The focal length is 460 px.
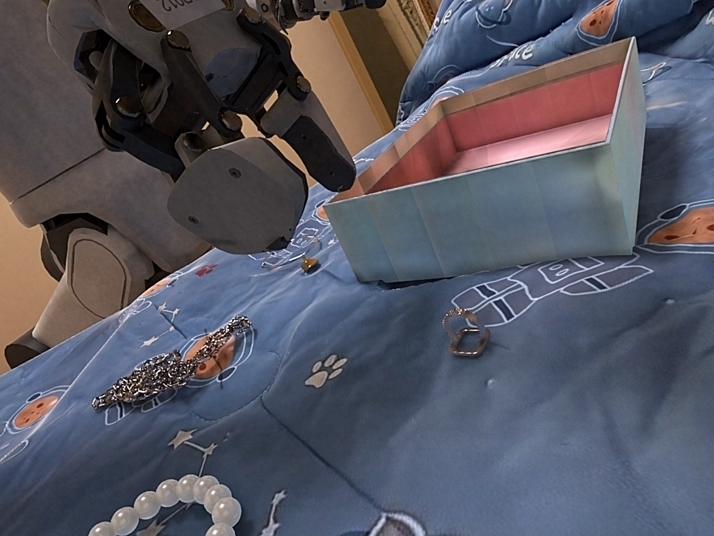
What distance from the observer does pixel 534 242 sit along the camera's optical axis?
0.707ft

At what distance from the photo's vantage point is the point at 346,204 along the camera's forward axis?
0.258 meters

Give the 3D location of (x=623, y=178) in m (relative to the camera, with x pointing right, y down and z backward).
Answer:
(0.115, -0.039, -0.197)

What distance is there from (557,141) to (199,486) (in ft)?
1.058

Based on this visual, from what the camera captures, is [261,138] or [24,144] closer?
[261,138]

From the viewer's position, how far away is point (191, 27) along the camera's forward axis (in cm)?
17.3

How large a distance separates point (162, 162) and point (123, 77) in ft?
0.098

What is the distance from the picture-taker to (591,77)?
33.7cm

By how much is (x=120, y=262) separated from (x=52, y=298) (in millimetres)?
232

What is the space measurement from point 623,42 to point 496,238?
206 mm

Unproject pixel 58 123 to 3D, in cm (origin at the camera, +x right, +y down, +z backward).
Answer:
(-38.2, -18.4, -58.2)

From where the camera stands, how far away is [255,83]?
0.683 feet

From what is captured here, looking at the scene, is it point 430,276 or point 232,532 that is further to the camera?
point 430,276

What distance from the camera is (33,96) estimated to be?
56.6 cm

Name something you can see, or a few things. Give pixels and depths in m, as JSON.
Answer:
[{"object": "open box", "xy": [570, 196], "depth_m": 0.195}, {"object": "white pearl bracelet", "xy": [231, 511], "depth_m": 0.157}, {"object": "silver chain necklace", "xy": [192, 366], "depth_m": 0.271}, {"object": "brown accessory", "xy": [466, 313], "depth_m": 0.182}]

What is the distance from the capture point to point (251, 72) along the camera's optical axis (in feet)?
0.676

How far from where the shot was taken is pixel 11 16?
0.548m

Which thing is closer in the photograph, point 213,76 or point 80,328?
point 213,76
